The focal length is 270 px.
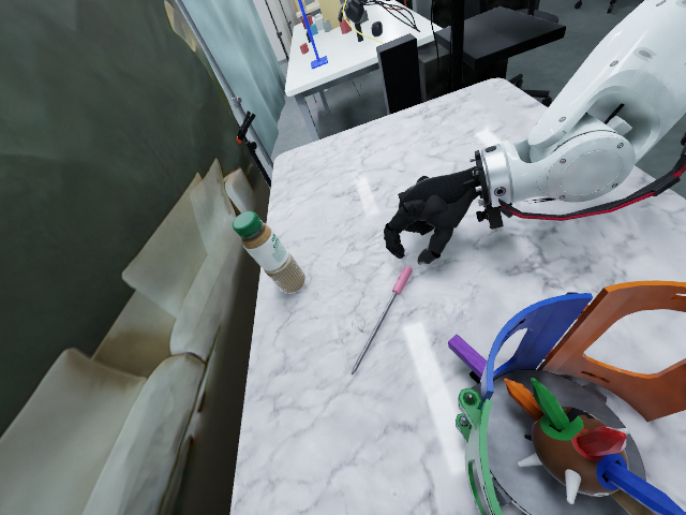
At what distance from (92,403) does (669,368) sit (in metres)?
0.674

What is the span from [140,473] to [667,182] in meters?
0.806

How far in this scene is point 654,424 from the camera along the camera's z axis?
0.871 ft

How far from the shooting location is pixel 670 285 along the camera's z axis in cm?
17.1

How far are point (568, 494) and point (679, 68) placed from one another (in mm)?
392

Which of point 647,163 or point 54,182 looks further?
point 647,163

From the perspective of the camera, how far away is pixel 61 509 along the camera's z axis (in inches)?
13.57

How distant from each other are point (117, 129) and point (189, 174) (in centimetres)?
18.4

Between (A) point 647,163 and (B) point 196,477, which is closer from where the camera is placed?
(B) point 196,477

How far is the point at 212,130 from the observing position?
2.559ft

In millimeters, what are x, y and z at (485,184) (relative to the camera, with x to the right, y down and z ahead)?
(180, -93, 343)

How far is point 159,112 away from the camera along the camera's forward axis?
56.9 cm

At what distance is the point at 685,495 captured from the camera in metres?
0.234

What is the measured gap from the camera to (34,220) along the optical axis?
0.345 meters

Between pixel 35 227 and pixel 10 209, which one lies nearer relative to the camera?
pixel 10 209

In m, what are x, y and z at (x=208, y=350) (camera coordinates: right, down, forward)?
(-0.317, 0.219, 0.638)

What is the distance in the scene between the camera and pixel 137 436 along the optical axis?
45.0 cm
